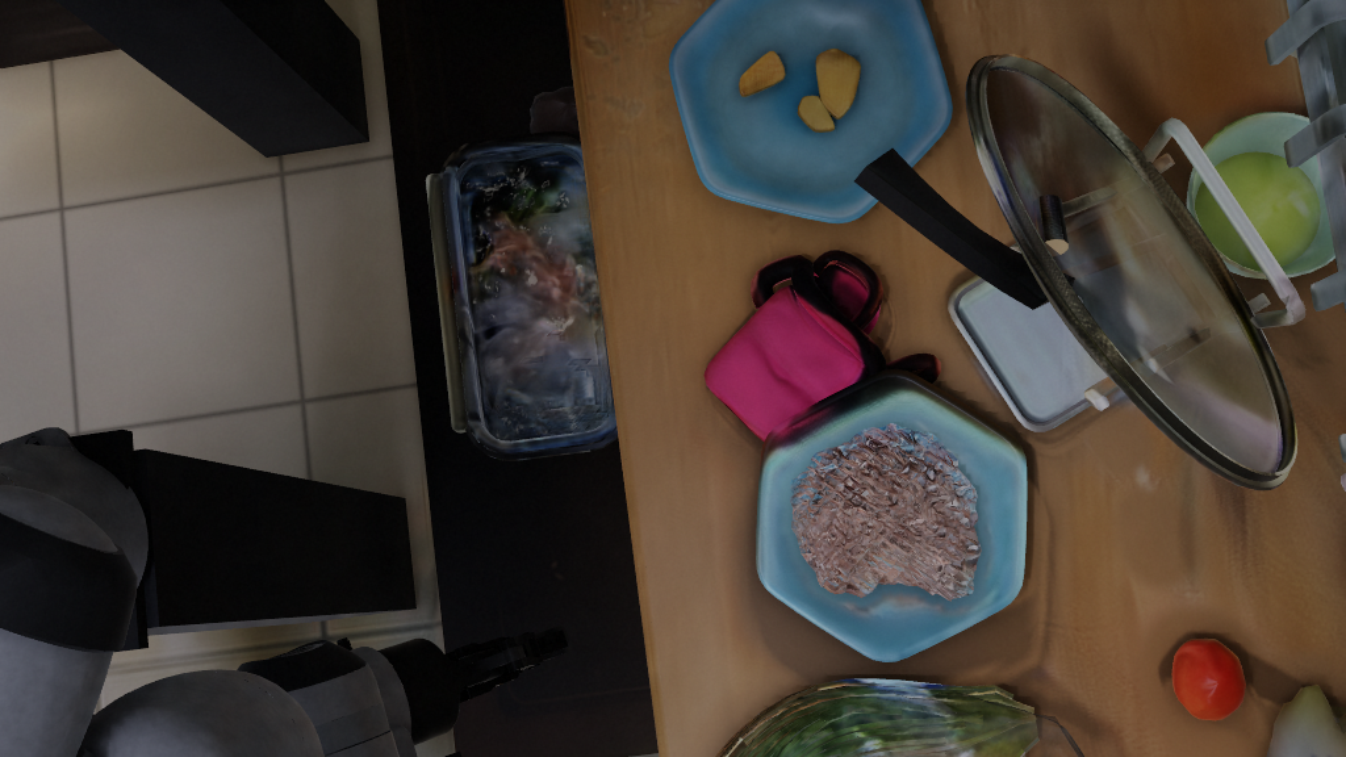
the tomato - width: 1.9 inches.
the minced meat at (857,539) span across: 5.3 inches.
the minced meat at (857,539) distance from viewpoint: 44.2 inches.
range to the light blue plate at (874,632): 44.4 inches.
